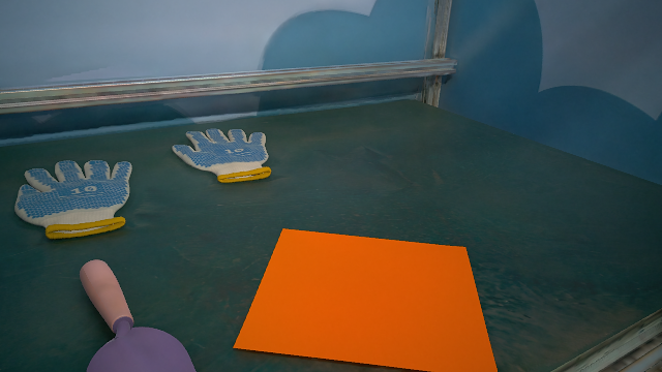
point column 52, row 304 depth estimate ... 44.4 centimeters
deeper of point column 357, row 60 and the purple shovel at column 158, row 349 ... point column 357, row 60
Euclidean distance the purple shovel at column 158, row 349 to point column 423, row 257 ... 28.2 centimeters
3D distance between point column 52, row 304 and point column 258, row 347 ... 18.3 centimeters
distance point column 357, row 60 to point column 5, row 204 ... 68.9 centimeters
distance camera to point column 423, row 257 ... 54.6 centimeters
